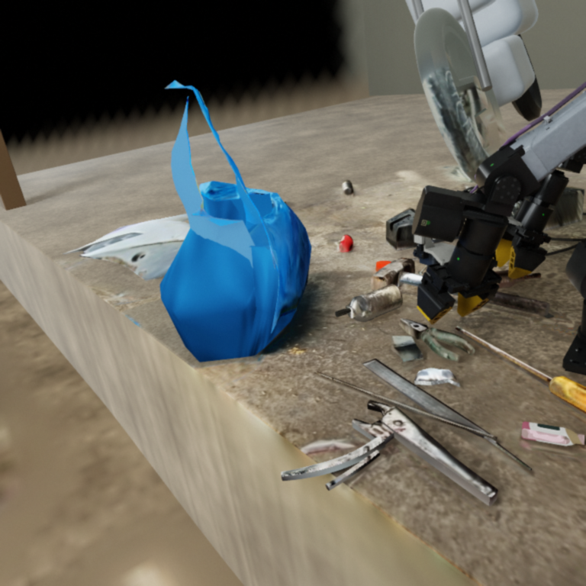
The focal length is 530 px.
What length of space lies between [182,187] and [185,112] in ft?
0.382

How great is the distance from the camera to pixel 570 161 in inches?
36.64

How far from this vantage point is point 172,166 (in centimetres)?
87.6

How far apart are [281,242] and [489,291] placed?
1.154 ft

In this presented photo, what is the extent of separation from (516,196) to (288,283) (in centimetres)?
41.5

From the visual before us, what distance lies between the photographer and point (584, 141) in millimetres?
692

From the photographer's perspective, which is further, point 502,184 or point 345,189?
point 345,189

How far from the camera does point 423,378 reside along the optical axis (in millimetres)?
804

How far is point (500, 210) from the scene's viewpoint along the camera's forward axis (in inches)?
28.56

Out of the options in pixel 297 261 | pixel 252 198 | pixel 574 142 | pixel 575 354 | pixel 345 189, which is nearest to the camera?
pixel 574 142

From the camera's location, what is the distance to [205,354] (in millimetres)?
944

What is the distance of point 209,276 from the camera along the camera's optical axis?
2.938 ft

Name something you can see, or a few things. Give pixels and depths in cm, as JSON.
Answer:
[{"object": "blue plastic bag", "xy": [220, 267], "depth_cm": 89.4}, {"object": "crumpled scrap", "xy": [443, 375], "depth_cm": 80.4}, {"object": "locking pliers", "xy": [414, 442], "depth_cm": 66.5}, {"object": "flat grey metal bar", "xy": [404, 387], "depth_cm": 79.9}]

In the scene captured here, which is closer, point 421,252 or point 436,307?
point 436,307

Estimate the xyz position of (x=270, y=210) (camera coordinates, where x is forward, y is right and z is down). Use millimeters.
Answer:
(1106, -47, -172)

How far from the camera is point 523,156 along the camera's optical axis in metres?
0.703

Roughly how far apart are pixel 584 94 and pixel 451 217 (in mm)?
225

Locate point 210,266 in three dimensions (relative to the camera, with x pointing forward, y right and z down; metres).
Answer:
(0.893, -0.139, -0.044)
